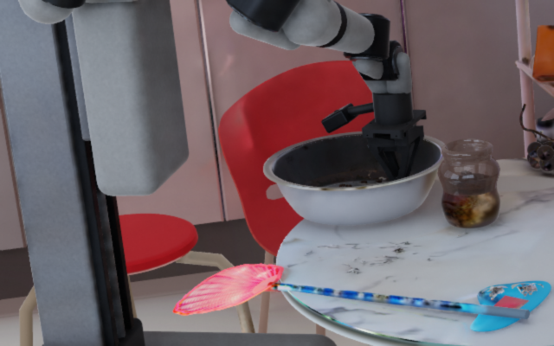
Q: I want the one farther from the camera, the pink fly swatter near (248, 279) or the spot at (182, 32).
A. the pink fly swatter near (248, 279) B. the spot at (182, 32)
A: B. the spot at (182, 32)
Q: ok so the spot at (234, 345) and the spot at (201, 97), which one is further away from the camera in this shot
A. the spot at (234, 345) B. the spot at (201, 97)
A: B. the spot at (201, 97)
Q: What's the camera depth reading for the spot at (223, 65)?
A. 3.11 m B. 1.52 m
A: A. 3.11 m
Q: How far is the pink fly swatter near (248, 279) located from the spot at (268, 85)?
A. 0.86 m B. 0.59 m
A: A. 0.86 m
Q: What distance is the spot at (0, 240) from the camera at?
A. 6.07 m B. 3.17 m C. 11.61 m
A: B. 3.17 m
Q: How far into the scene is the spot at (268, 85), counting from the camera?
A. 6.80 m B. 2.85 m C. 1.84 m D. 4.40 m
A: B. 2.85 m
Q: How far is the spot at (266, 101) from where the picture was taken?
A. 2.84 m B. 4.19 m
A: A. 2.84 m
